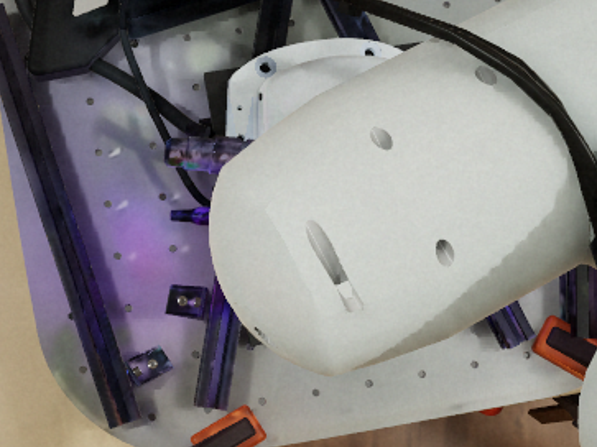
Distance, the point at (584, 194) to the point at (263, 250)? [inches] Around 5 inches.
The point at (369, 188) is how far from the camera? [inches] Around 14 inches.
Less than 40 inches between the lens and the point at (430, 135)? Yes.
